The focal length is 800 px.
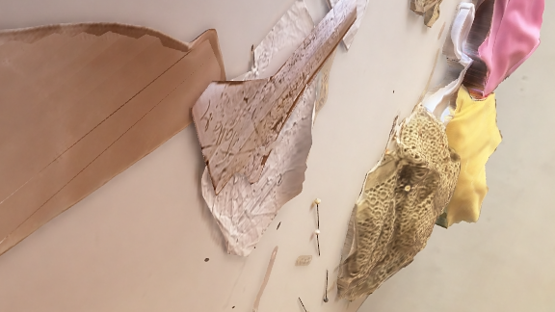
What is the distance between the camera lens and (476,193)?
1081 mm

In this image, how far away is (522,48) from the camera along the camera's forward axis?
1.047m

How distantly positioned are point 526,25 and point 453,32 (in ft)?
0.453

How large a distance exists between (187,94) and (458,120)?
0.600 metres

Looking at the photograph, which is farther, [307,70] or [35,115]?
[307,70]

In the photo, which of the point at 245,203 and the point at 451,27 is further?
the point at 451,27

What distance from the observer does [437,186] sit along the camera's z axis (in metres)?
0.951

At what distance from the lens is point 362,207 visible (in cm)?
89.0

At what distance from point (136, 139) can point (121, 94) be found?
3.6 centimetres

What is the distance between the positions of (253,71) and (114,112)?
0.496 ft

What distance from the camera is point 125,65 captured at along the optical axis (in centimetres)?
42.6

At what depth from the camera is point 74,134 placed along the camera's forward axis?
40.7 cm

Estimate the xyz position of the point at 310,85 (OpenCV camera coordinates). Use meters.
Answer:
(0.026, -0.057, 0.656)

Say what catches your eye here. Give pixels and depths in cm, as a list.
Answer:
- white fabric strip [459, 30]: 95.6 cm
- pink cloth [493, 39]: 101.9 cm

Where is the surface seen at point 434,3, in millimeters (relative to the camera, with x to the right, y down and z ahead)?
(155, -153, 833)

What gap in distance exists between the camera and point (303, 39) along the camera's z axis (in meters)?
0.612

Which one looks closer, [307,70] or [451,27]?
[307,70]

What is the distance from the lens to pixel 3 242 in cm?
38.6
